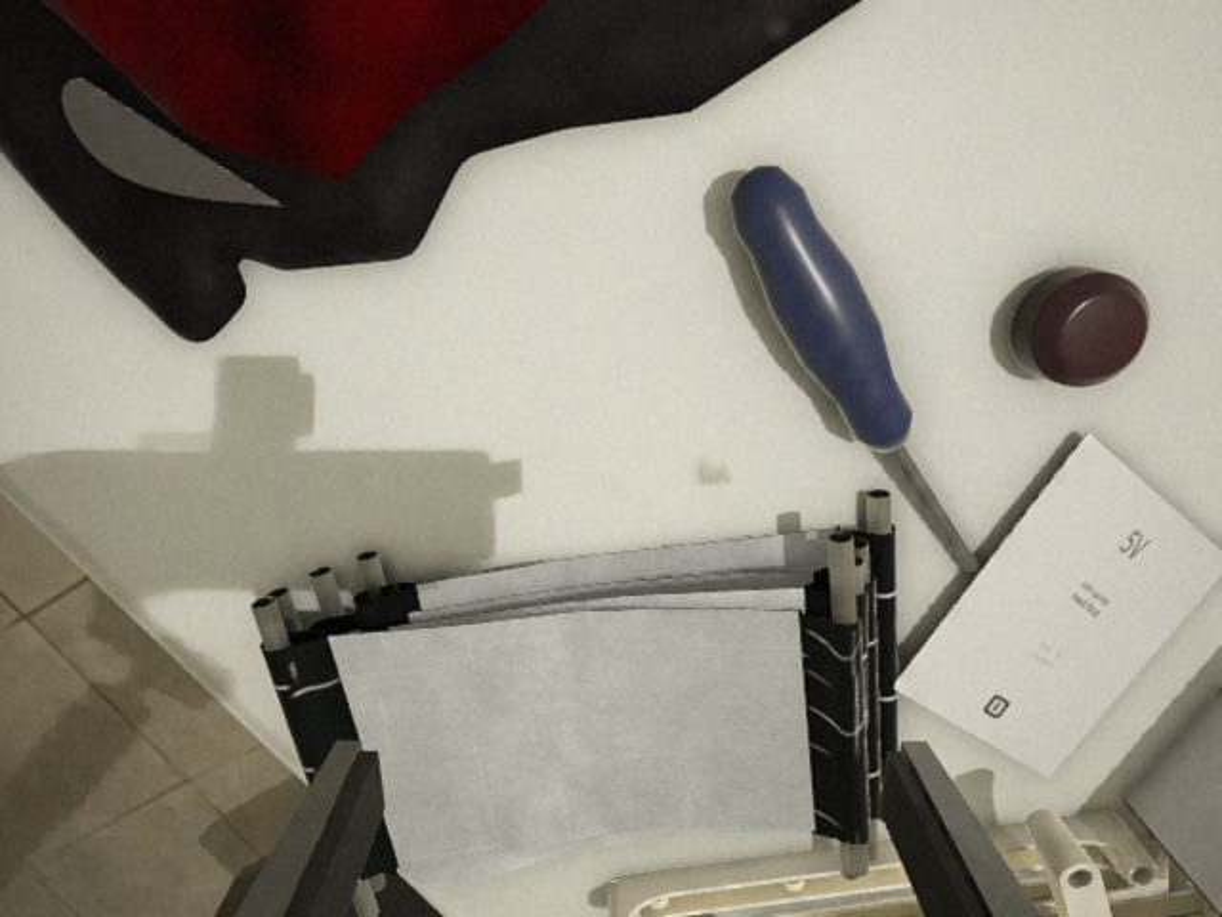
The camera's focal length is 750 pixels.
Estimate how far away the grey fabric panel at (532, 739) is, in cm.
32.7
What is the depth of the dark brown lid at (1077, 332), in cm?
27.0
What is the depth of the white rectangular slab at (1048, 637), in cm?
33.5
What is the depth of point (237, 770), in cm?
134.7
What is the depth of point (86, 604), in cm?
123.3
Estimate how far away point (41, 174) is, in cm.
27.4
